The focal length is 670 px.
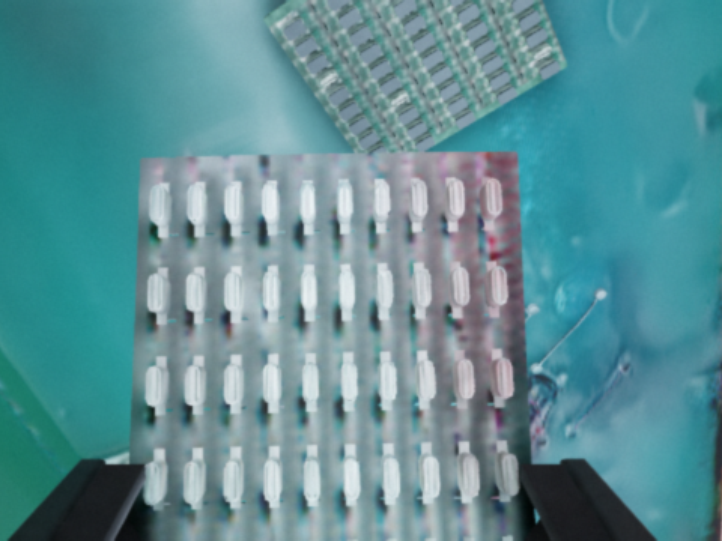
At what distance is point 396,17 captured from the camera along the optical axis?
0.24 metres

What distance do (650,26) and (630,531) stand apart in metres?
0.24

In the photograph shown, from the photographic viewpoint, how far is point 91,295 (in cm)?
29.2

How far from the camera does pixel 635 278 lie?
1.135ft

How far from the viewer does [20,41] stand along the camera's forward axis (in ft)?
0.77

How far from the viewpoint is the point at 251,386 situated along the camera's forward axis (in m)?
0.14

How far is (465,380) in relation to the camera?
13.1 centimetres

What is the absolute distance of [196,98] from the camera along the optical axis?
0.26 m

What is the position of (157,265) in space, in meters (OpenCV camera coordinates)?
(-0.042, -0.001, 0.138)

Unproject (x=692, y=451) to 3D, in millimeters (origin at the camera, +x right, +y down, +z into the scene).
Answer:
(206, 113, 426)

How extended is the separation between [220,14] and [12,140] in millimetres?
93

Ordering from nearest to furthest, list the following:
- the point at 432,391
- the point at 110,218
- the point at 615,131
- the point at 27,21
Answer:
the point at 432,391
the point at 27,21
the point at 110,218
the point at 615,131

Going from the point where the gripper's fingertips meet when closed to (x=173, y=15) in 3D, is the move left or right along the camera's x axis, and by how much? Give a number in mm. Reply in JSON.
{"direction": "left", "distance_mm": 62}

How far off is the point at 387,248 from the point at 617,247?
0.745 ft

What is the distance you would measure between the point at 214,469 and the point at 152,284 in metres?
0.04

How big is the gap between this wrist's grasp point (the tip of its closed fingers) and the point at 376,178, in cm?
6.4

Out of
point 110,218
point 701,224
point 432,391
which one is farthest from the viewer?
point 701,224

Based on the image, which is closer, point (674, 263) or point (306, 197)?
point (306, 197)

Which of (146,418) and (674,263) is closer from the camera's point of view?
(146,418)

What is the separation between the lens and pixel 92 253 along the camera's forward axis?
0.28 meters

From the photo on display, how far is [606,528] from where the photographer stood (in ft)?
0.34

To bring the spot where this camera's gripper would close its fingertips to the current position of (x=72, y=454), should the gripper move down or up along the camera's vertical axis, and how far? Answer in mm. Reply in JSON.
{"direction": "down", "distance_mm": 106}

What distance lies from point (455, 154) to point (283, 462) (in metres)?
0.07

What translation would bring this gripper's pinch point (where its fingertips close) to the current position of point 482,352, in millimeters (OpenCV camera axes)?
(30, -27, 3)

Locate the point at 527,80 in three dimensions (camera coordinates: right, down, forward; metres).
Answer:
(0.066, -0.075, 0.269)

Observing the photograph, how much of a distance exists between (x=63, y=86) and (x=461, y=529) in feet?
0.69
